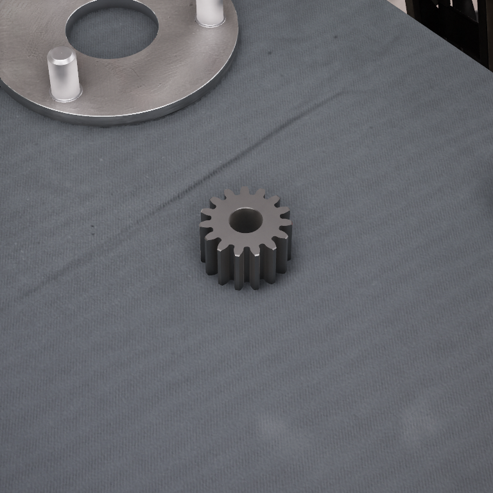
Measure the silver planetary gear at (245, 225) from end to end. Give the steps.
Real size ~ 4.5 cm
Edge pixels: (244, 186), (248, 282)
Apparent size = sqrt((248 - 244)**2 + (282 - 186)**2) = 96 px
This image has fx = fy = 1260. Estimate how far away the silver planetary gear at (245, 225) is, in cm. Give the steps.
Distance = focal length * real size / apparent size = 1260 * 4.5 / 96 = 59.1 cm
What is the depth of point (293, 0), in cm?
71.0
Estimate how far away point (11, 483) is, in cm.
51.5
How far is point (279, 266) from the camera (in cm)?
58.1
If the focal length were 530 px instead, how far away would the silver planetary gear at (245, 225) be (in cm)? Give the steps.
Distance = focal length * real size / apparent size = 530 * 4.5 / 96 = 24.8 cm
